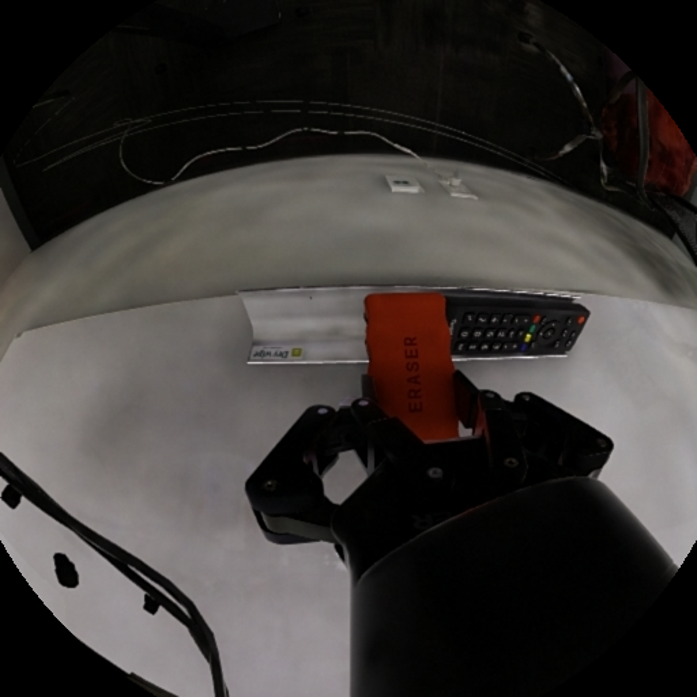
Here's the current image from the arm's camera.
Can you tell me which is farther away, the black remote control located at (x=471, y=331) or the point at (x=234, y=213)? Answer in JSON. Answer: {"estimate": "point at (x=234, y=213)"}
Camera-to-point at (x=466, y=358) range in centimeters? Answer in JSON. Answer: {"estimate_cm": 21.7}
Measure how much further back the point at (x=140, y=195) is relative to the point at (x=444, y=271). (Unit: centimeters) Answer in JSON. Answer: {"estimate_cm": 41.8}
